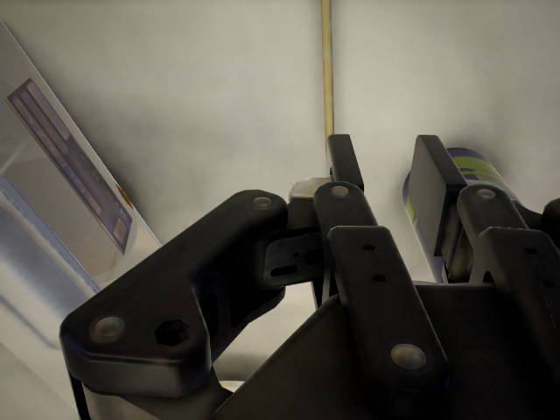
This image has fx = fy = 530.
Query: Depth check: is the spot at [150, 301] in front of the spot at [161, 171] from the camera's point of view? Yes or no?
Result: Yes.
Query: distance camera the long wooden skewer at [328, 113]
Result: 269 mm.
Query: Distance of the spot at [218, 72] from the lens?
Result: 262 mm.
